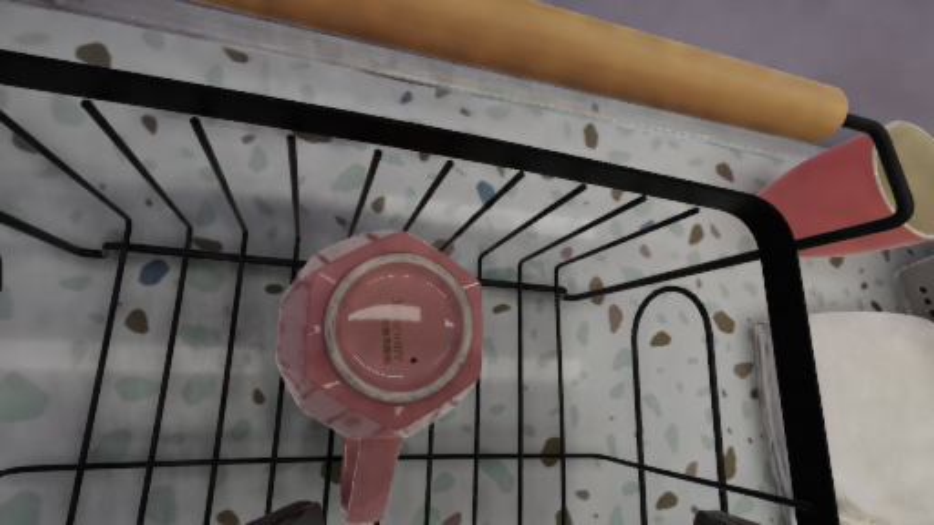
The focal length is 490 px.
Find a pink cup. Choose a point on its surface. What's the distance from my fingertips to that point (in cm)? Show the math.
Where the fingertips would meet: at (503, 497), depth ≈ 10.7 cm
Pink cup: at (349, 330), depth ≈ 15.1 cm
Forward = object depth − fingertip depth = 15.1 − 10.7 = 4.4 cm
Right of the fingertips ≈ -4.5 cm
Down from the fingertips ≈ -3.0 cm
Distance = √(forward² + right² + down²) = √(4.4² + (-4.5)² + (-3.0)²) = 7.0 cm
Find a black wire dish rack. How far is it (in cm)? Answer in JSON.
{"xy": [422, 26], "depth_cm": 11.3}
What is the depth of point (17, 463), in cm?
22.4
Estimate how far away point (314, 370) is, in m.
0.145
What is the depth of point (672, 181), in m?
0.179
